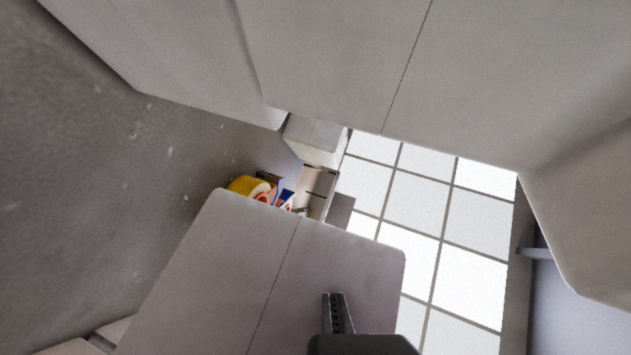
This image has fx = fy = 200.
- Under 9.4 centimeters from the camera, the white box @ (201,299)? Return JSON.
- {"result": false}
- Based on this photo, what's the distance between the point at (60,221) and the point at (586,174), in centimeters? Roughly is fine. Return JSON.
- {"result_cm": 34}
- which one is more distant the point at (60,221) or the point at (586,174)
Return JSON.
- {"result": "point at (60,221)"}
